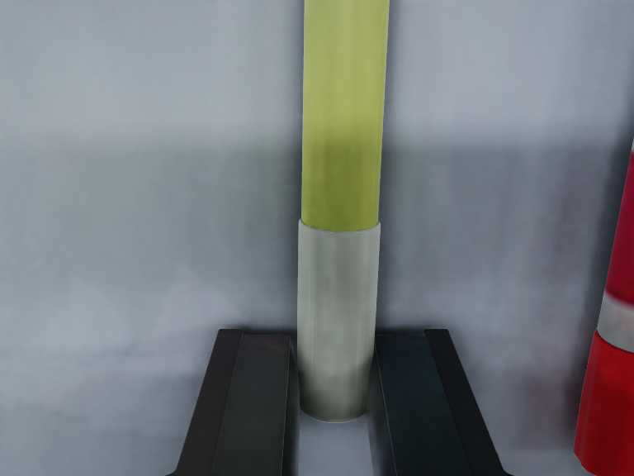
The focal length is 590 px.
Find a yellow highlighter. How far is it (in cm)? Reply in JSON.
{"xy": [352, 157], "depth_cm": 10.0}
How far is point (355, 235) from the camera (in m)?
0.104
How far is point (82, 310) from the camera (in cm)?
12.5
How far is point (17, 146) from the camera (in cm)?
11.4
